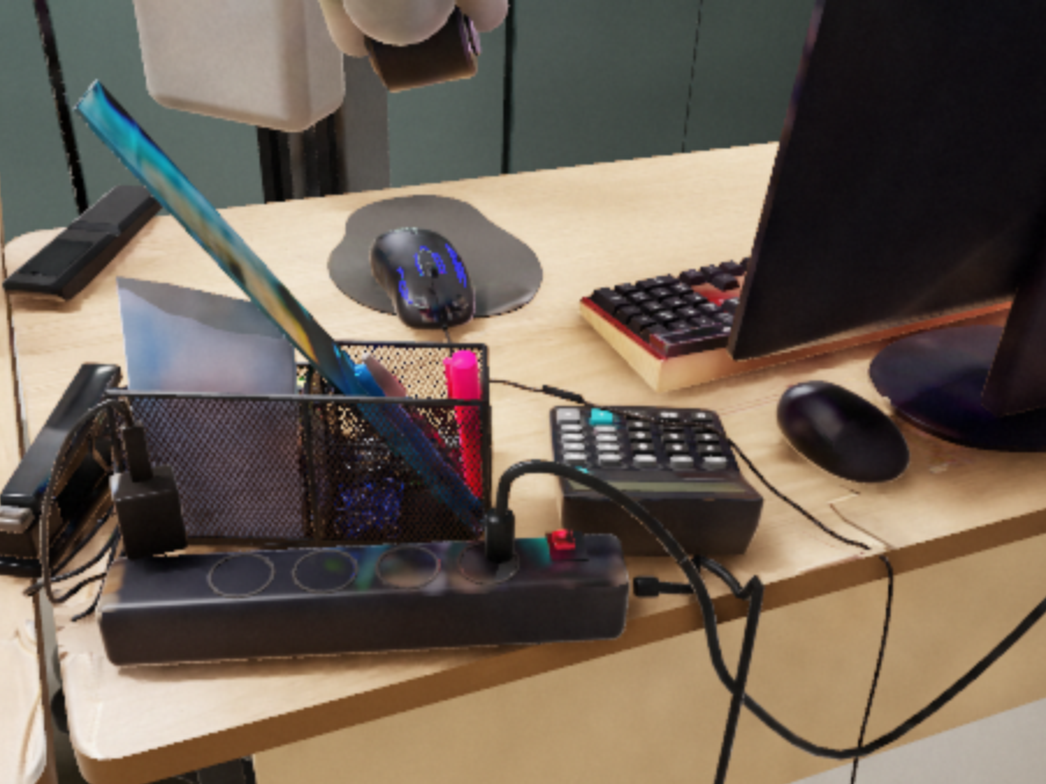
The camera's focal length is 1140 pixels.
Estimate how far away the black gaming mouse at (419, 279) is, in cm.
92.6
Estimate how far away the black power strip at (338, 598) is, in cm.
58.0
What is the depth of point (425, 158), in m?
2.538
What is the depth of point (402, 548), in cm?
61.5
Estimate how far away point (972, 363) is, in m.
0.850
